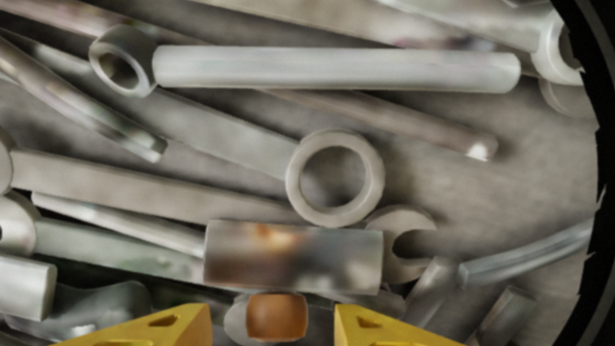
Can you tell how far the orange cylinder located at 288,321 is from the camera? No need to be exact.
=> 9 cm.
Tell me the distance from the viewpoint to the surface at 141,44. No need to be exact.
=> 7 cm.
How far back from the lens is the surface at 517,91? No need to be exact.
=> 9 cm.
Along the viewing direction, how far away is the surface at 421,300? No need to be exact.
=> 11 cm.
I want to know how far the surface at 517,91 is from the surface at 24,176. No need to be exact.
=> 12 cm.
